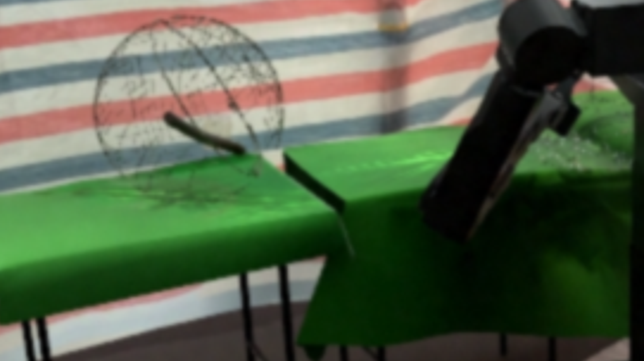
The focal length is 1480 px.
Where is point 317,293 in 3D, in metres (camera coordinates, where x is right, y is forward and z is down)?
(-0.009, 2.876, 0.219)

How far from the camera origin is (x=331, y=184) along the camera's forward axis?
9.897 feet

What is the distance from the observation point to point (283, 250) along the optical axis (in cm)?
279.1

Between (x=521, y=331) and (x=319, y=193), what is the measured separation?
1.643 feet

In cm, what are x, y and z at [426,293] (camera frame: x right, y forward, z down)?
(20.8, 293.9, 22.4)

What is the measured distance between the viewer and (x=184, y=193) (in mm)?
3012

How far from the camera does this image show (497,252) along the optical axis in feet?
9.80

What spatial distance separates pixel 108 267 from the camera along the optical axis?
270.2 cm

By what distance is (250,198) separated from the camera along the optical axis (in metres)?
2.95

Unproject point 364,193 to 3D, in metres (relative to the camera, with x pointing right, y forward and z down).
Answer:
(0.085, 2.942, 0.026)

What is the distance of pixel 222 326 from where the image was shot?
3805 mm

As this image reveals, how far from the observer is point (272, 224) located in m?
2.81

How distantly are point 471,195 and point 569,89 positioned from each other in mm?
439

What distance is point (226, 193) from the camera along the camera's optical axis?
2959mm
